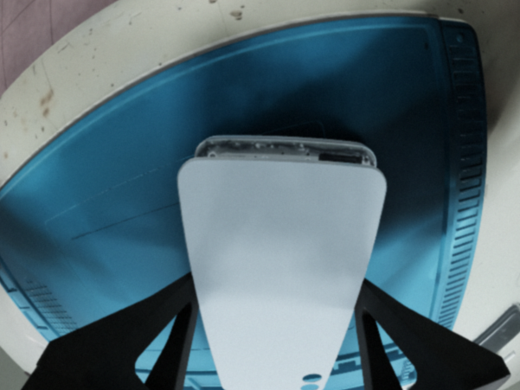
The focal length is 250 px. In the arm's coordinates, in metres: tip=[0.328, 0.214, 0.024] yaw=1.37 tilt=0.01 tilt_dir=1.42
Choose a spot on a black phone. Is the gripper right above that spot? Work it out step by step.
Black phone: at (498, 328)
Spot straight below the gripper: (278, 269)
Gap right in the picture ≈ 0.225 m
Gap up in the picture ≈ -0.082 m
Picture right, in the arm's axes = (cos(yaw), sin(yaw)) = (cos(1.37), sin(1.37)) = (0.199, 0.980)
Picture up, in the arm's axes = (-sin(yaw), cos(yaw)) = (-0.980, 0.199)
Move = gap right × picture right + gap up × picture up = 0.225 × (0.199, 0.980) + (-0.082) × (-0.980, 0.199) = (0.125, 0.204) m
New position = tip + move = (0.328, 0.214) + (0.125, 0.204) = (0.453, 0.418) m
Distance to move = √(0.125² + 0.204²) = 0.239 m
Lined up (within 0.02 m)? 0.239 ≥ 0.02, so no
